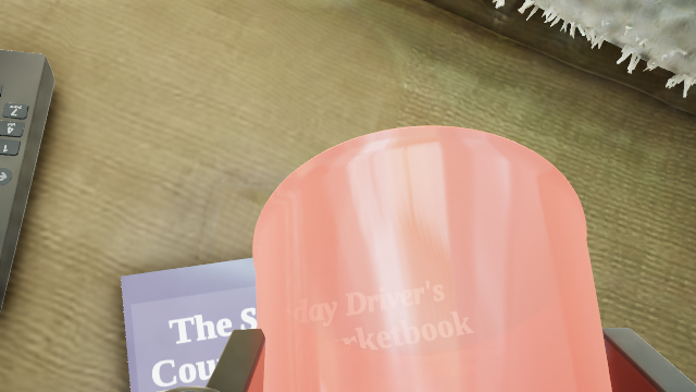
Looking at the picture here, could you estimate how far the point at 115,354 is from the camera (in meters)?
0.347

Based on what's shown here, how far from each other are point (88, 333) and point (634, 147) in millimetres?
292

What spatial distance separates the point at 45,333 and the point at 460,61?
0.845 feet

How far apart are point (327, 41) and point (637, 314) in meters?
0.213

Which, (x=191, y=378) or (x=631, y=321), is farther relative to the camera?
(x=631, y=321)

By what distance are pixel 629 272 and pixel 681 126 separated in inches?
4.33

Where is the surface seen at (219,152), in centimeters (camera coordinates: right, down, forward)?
(-6.4, -2.1, 39.8)

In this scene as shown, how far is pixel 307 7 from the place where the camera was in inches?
18.00

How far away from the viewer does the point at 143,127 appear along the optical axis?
0.398 meters

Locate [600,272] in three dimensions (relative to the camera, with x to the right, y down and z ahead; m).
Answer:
(0.121, 0.037, 0.387)

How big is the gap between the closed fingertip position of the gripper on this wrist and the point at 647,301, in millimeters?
245

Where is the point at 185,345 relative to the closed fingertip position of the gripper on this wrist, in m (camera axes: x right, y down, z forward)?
(-0.085, 0.028, 0.175)

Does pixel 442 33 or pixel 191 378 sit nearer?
pixel 191 378

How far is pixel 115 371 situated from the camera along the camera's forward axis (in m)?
0.344

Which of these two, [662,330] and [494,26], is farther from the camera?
[494,26]

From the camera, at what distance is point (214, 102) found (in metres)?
0.412

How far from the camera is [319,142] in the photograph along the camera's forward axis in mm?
408

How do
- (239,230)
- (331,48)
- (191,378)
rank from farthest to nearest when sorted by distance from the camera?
(331,48), (239,230), (191,378)

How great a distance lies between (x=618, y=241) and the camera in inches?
15.55

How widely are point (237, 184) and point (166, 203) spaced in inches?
1.37

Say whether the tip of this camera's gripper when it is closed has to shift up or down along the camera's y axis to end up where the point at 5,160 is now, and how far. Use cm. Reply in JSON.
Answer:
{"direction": "up", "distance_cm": 5.1}

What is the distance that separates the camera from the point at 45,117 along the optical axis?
385 millimetres

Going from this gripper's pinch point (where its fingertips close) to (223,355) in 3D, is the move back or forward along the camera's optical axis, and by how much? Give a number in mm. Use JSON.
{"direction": "back", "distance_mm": 24}

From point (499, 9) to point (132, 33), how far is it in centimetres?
20.7

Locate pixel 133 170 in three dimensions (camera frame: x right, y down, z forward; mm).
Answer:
(-103, -12, 386)

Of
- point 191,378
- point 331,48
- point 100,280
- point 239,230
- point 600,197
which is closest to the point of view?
point 191,378

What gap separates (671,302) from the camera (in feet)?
1.245
